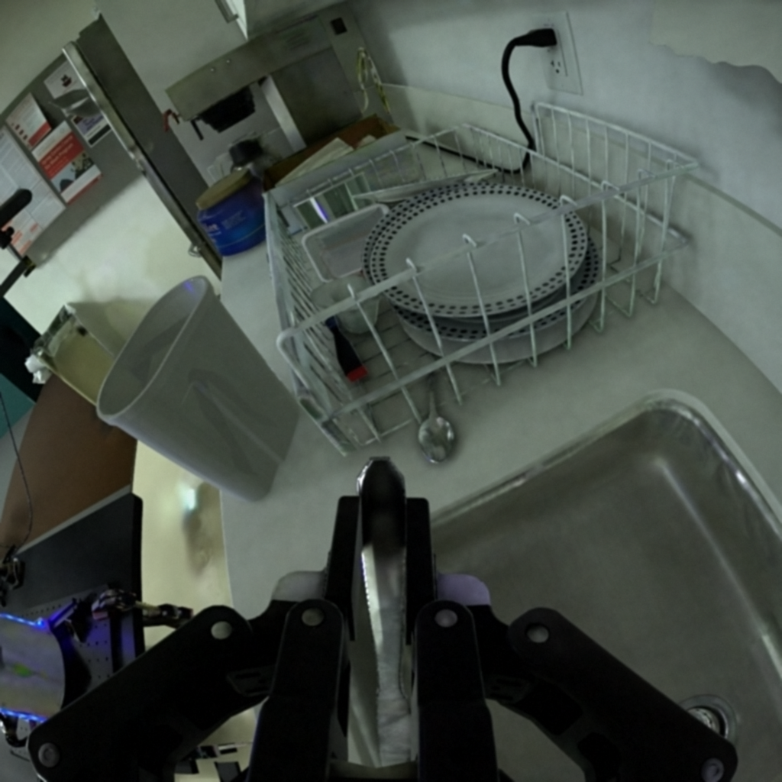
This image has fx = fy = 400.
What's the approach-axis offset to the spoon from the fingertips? 254 millimetres
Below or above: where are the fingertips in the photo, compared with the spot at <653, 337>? Below
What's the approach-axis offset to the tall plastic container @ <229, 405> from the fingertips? 224 millimetres
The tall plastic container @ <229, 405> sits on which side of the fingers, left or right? Left
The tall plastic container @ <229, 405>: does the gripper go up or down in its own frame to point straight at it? Down
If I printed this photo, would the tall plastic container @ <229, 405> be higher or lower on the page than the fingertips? Higher
